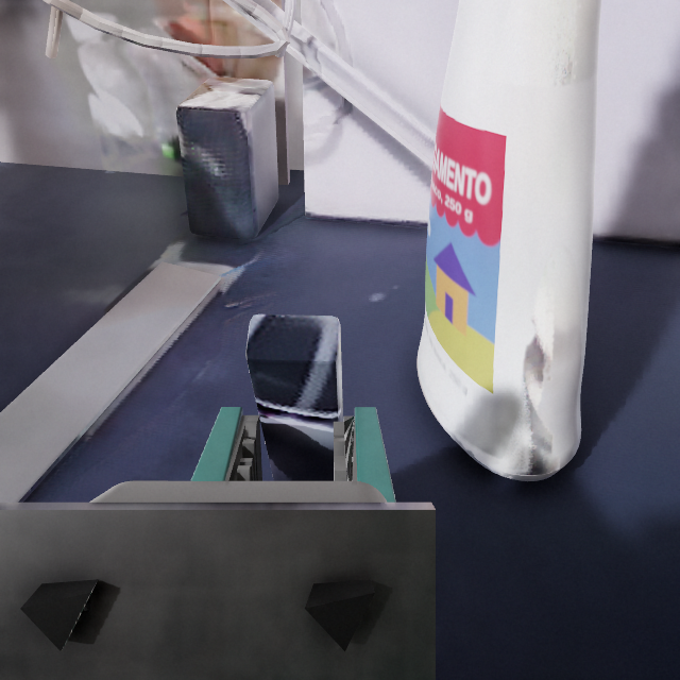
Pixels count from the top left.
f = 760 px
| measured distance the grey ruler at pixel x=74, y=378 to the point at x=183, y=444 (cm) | 5.3 |
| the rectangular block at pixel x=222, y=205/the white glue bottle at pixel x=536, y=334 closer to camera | white glue bottle |
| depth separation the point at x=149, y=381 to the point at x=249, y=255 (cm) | 7.8 |
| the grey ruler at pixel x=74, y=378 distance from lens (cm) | 26.7 |
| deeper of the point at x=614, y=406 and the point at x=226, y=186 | point at x=226, y=186 |
